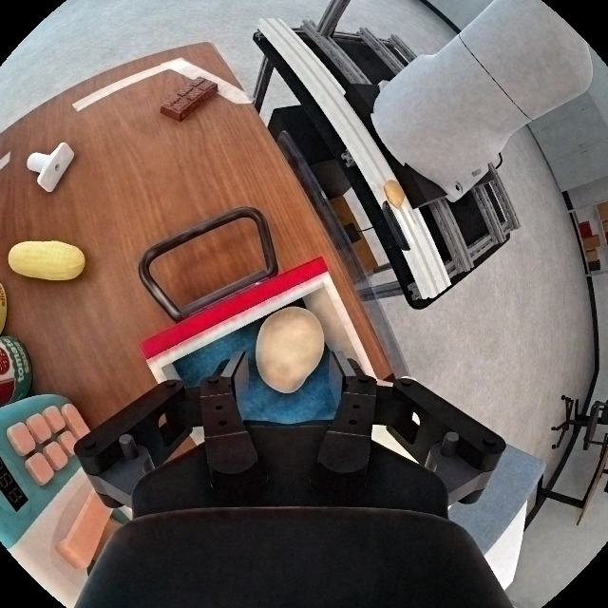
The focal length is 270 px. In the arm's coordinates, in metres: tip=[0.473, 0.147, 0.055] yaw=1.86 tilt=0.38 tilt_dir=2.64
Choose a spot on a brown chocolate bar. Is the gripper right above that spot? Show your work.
Brown chocolate bar: at (199, 94)
Where the gripper would land: (275, 361)
Gap right in the picture ≈ -0.083 m
Gap up in the picture ≈ 0.262 m
Picture right, in the arm's axes = (cos(yaw), sin(yaw)) = (cos(1.86), sin(1.86)) = (-0.285, 0.958)
Picture up, in the arm's axes = (-sin(yaw), cos(yaw)) = (-0.958, -0.285)
Move = gap right × picture right + gap up × picture up = -0.083 × (-0.285, 0.958) + 0.262 × (-0.958, -0.285) = (-0.227, -0.154) m
Goal = tip + move = (0.473, 0.147) + (-0.227, -0.154) = (0.246, -0.007) m
Distance to move = √((-0.227)² + (-0.154)²) = 0.274 m
Lined up (within 0.02 m)? 0.274 ≥ 0.02, so no
